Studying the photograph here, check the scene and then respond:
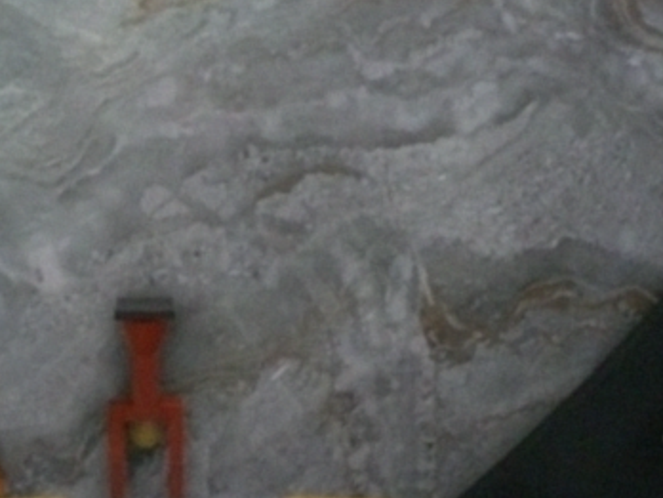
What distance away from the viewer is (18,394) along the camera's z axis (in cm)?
23.5

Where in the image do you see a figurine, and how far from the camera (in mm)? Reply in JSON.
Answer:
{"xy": [153, 319], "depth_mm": 224}

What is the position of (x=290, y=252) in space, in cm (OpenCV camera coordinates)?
(-1.5, 0.1, 25.4)

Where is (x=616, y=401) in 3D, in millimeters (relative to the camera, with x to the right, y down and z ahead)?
(128, 66, 292)

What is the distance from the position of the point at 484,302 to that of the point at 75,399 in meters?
0.162

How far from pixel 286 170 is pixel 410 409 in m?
0.106

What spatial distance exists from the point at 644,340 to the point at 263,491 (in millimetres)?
175

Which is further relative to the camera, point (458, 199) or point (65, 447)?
point (458, 199)

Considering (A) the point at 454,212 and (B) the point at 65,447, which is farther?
(A) the point at 454,212

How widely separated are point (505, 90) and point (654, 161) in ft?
0.270

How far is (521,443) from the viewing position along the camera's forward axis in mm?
288

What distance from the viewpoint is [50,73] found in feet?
0.731

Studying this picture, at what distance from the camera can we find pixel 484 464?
0.289 metres

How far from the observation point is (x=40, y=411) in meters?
0.238

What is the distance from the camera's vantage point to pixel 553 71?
10.72 inches

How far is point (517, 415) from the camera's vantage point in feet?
0.949

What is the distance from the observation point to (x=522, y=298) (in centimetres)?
28.2
